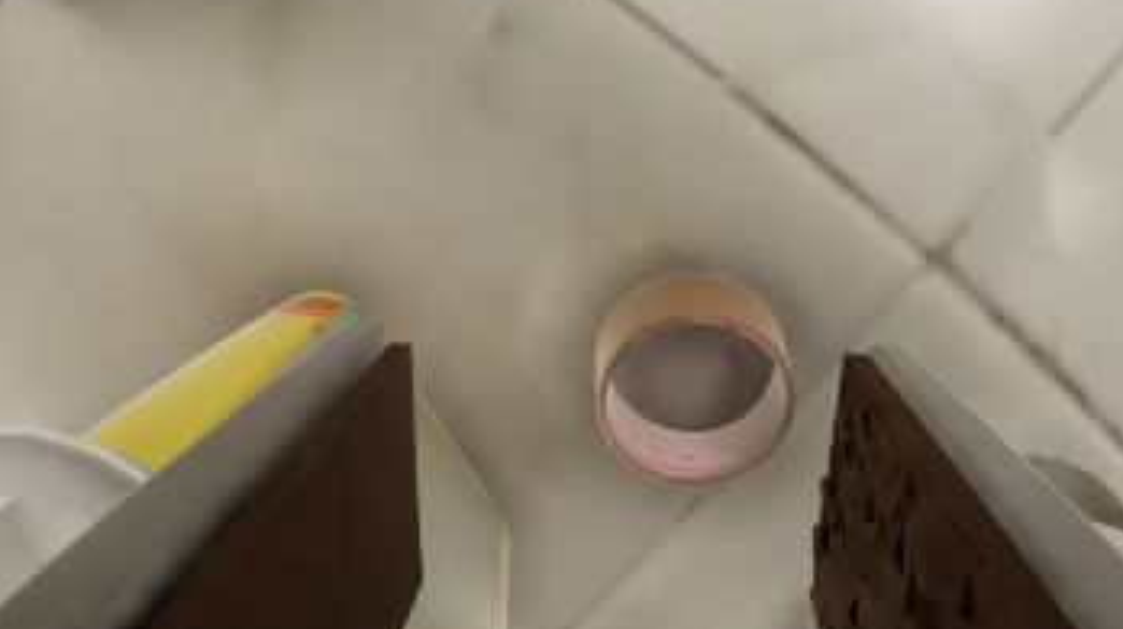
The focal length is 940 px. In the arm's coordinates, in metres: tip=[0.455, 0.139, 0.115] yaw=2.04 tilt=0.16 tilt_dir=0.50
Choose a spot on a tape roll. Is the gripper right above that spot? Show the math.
Tape roll: at (695, 462)
Where the gripper would land: (628, 232)
Offset right in the picture ≈ 0.013 m
Offset up in the picture ≈ -0.036 m
Picture right, in the arm's axes = (cos(yaw), sin(yaw)) = (cos(2.04), sin(2.04)) = (-0.452, 0.892)
Picture up, in the arm's axes = (-sin(yaw), cos(yaw)) = (-0.892, -0.452)
Move = offset right × picture right + offset up × picture up = 0.013 × (-0.452, 0.892) + (-0.036) × (-0.892, -0.452) = (0.026, 0.028) m
Goal = tip + move = (0.455, 0.139) + (0.026, 0.028) = (0.481, 0.167) m
Distance to move = √(0.026² + 0.028²) = 0.038 m
Lined up (within 0.02 m)? 0.038 ≥ 0.02, so no
